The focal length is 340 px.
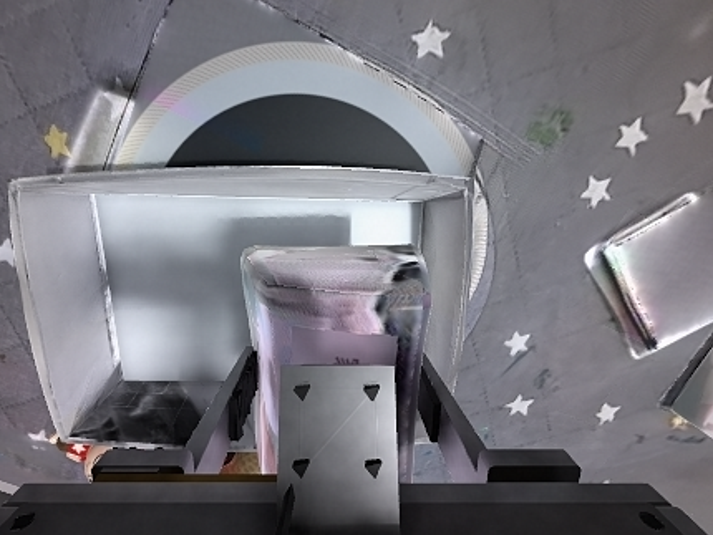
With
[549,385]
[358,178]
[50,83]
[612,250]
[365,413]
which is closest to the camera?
[365,413]

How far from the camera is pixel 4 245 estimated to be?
0.253 metres

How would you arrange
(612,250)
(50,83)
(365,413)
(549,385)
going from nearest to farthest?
1. (365,413)
2. (50,83)
3. (612,250)
4. (549,385)

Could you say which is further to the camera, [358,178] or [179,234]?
[179,234]

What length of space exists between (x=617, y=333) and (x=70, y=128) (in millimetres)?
493

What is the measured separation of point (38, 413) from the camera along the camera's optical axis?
0.979ft

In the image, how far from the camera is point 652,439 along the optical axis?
373 millimetres

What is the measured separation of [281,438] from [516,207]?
0.894ft

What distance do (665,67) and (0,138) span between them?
1.655 ft

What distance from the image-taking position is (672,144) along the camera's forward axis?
0.943ft

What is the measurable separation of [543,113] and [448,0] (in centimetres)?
10.8

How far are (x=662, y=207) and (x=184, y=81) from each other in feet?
1.290

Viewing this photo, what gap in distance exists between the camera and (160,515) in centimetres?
7.6

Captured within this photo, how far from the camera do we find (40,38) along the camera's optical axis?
0.217 metres

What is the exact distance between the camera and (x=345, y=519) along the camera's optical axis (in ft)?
0.246

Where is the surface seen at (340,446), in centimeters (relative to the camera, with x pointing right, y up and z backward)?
(-0.5, -4.0, -7.7)

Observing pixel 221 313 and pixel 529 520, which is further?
pixel 221 313

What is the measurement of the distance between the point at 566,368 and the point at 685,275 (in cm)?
12.7

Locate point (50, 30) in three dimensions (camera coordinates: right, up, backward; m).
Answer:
(-0.220, 0.169, -0.217)

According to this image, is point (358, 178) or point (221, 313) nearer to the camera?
point (358, 178)

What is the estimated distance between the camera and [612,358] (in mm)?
340

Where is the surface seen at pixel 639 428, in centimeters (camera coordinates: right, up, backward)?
(27.6, -15.9, -36.7)

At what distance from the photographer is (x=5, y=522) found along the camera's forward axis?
0.233 feet
